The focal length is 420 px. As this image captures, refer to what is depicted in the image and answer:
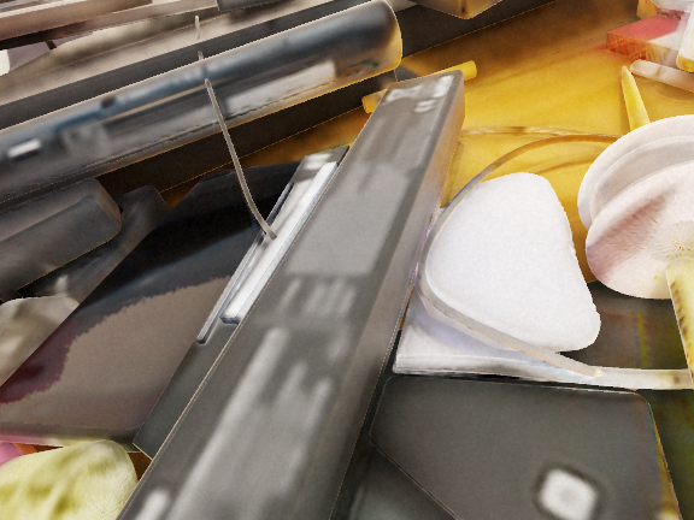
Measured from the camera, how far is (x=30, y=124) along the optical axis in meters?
0.181

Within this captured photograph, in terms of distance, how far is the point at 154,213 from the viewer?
0.703 ft

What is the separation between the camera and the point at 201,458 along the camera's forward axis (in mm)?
79

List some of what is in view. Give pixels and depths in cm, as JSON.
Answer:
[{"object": "dark grey laptop battery", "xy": [286, 311], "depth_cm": 10.0}, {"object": "black rounded block", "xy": [17, 243], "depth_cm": 16.9}]

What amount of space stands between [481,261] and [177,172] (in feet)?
0.683

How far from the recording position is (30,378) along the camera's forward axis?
13.2 cm

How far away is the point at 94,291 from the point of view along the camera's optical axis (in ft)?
0.535

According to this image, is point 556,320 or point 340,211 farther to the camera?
point 340,211

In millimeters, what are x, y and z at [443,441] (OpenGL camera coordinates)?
(23, -43, -98)

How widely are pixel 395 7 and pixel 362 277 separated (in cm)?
28.7

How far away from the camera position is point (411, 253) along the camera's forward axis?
0.392 feet

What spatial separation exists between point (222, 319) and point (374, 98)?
0.191 meters

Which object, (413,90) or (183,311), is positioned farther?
(413,90)

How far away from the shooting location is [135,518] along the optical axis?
0.075 m

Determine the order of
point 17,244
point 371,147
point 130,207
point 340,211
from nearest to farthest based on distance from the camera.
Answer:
point 340,211 < point 371,147 < point 17,244 < point 130,207

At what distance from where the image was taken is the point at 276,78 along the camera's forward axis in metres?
0.185

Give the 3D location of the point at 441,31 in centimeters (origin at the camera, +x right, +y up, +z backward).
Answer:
(7.1, 17.2, -31.4)

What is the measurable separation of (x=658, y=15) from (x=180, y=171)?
289 mm
